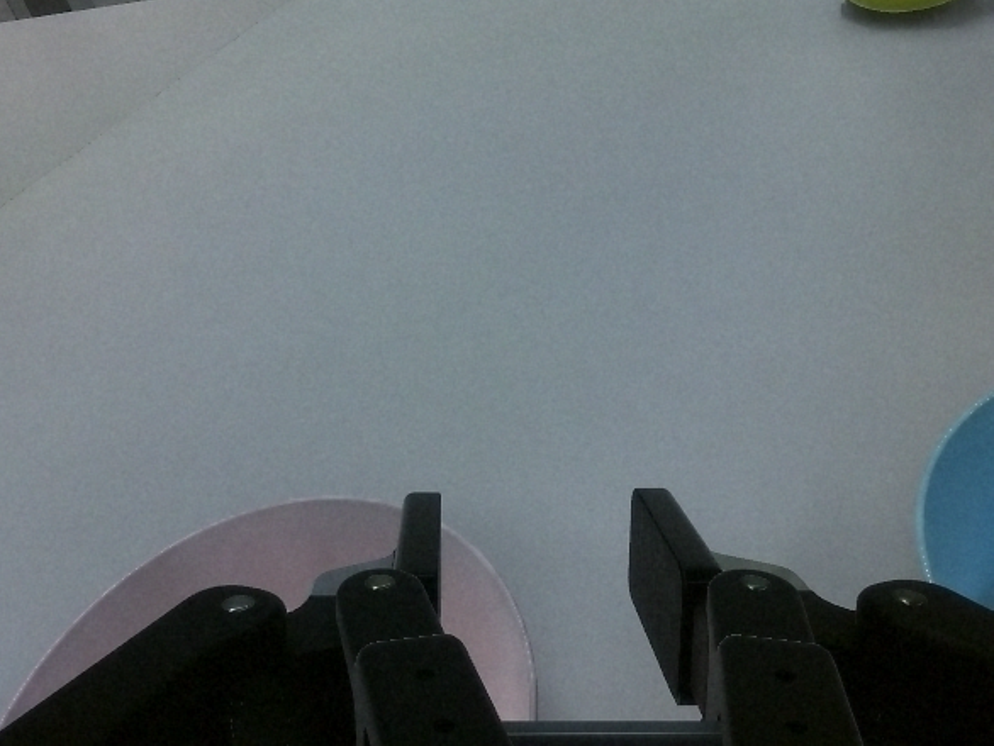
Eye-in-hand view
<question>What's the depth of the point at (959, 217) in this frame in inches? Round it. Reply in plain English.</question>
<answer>Looking through the camera, the point at (959, 217) is about 13in away.</answer>
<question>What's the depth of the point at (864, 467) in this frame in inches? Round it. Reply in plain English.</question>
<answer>Looking through the camera, the point at (864, 467) is about 10in away.</answer>
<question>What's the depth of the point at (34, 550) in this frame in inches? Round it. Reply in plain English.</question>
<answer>Looking through the camera, the point at (34, 550) is about 12in away.</answer>
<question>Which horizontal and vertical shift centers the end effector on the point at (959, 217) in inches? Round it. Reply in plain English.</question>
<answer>Before approaching the point at (959, 217), the arm must first move 7in to the right and 2in up.</answer>
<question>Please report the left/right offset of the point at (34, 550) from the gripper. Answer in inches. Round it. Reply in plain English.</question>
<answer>Centering the tool tip on the point at (34, 550) calls for a sideways translation of 6in to the left.</answer>
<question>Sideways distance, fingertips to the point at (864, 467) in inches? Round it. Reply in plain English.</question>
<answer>The left/right gap between the gripper fingers and the point at (864, 467) measures 4in to the right.</answer>
